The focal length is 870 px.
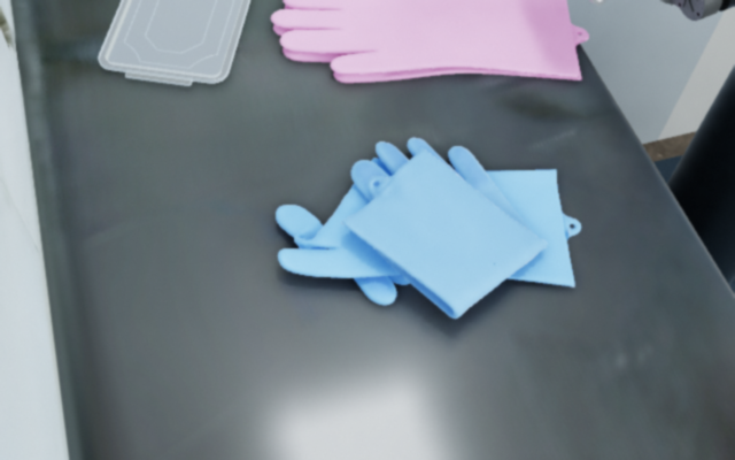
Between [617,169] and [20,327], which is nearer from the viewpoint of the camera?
[20,327]

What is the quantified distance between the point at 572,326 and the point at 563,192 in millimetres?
145

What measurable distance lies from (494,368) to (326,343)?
5.69 inches

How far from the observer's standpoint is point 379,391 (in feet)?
2.362

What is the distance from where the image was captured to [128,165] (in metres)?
0.835

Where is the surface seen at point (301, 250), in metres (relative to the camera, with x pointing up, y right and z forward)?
(-0.018, -0.059, 0.767)

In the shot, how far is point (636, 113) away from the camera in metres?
1.859

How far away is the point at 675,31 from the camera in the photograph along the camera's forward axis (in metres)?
1.661

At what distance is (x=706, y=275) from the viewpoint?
79.7cm

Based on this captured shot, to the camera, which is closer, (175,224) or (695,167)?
(175,224)

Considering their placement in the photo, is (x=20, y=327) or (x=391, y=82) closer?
(x=20, y=327)

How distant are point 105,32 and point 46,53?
65 mm

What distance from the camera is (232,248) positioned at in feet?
2.588

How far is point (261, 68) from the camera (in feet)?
2.991

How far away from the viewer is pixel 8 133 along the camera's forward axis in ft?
2.431

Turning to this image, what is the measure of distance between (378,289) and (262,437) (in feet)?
0.533

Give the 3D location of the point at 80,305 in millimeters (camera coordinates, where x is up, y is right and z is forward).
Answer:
(-65, -249, 750)
